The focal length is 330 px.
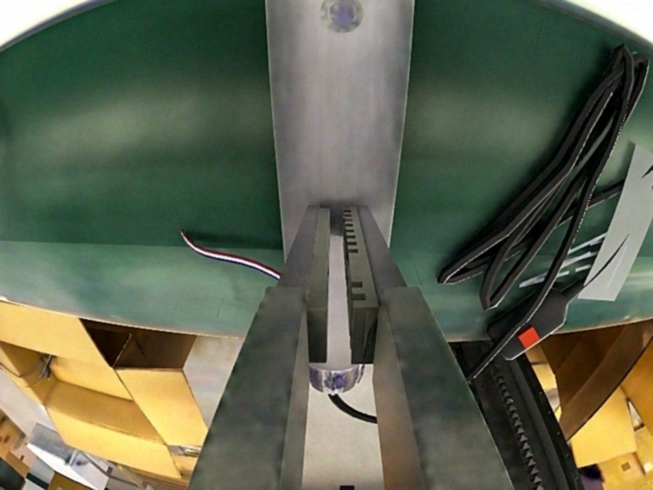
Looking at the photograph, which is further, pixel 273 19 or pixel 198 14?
pixel 198 14

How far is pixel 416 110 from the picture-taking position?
13.0cm

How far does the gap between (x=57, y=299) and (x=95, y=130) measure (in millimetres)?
152

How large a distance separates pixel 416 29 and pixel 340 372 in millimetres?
163

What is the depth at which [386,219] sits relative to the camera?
0.112 meters

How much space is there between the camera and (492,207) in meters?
0.151

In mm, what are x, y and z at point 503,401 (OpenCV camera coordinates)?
(275, 243, 417)

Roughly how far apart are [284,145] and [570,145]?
13.3 cm

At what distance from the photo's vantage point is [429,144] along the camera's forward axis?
0.449 feet

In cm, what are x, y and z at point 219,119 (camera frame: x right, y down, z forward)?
(-4.8, -5.6, 13.4)

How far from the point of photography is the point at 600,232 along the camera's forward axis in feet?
0.505

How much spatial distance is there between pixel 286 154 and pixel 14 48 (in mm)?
194

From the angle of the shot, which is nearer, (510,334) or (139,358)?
(510,334)

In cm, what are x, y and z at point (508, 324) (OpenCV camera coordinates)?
(11.0, 4.8, 17.3)

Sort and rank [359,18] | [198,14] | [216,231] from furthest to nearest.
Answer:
1. [216,231]
2. [198,14]
3. [359,18]

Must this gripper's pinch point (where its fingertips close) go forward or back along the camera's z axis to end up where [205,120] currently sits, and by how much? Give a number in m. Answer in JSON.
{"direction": "forward", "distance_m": 0.033}

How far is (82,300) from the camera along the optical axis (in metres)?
0.194

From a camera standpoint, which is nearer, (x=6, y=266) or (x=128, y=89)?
(x=128, y=89)

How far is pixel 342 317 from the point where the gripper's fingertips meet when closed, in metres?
0.047

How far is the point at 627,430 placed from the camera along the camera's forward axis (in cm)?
51.9

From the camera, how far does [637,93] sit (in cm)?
10.0

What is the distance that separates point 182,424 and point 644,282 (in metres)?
0.855

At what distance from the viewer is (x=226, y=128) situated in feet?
0.446

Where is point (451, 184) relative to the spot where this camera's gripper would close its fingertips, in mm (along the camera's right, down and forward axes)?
(55, -23, 45)

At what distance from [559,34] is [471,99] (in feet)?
0.201

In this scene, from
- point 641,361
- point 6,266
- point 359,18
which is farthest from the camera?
point 641,361

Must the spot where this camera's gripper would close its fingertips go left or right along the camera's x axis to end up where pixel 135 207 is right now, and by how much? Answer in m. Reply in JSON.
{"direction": "left", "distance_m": 0.107}
